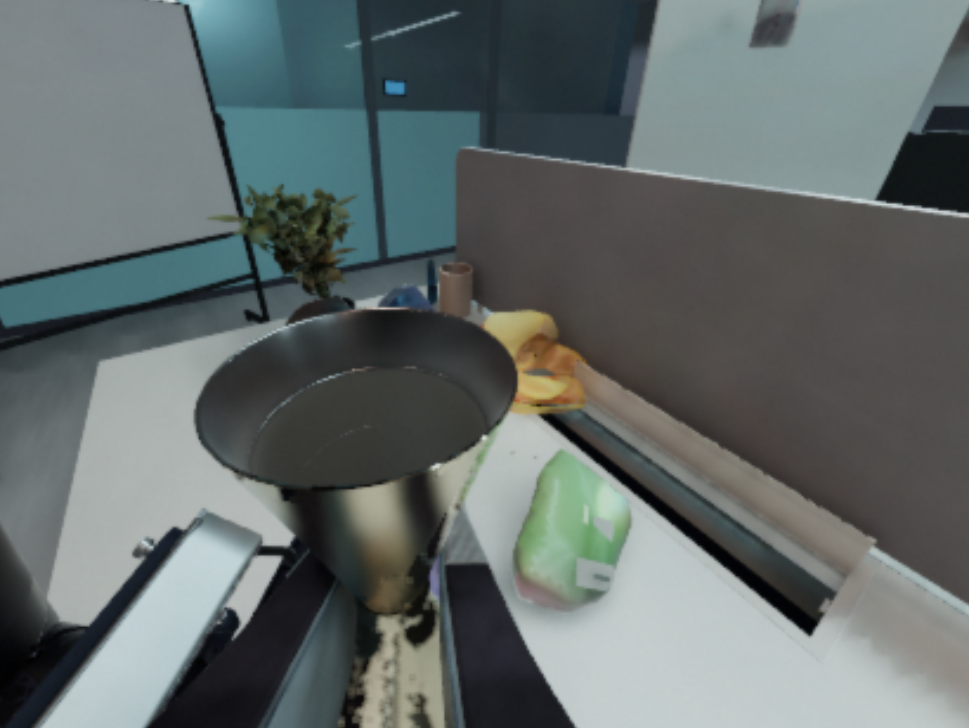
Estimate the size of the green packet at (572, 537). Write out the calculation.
Physical size ≈ 13.6 cm
Endpoints: (549, 609), (594, 473)
Size in pixels = √((594 − 549)² + (609 − 473)²) = 143 px
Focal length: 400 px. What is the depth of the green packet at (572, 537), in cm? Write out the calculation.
Distance from the camera = focal length × physical size ÷ size in pixels = 400 × 13.6 ÷ 143 = 38.0 cm
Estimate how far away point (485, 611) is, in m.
0.07
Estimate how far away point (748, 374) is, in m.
0.47
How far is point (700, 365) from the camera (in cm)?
50.9
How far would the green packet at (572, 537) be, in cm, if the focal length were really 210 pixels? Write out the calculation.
Distance from the camera = focal length × physical size ÷ size in pixels = 210 × 13.6 ÷ 143 = 20.0 cm
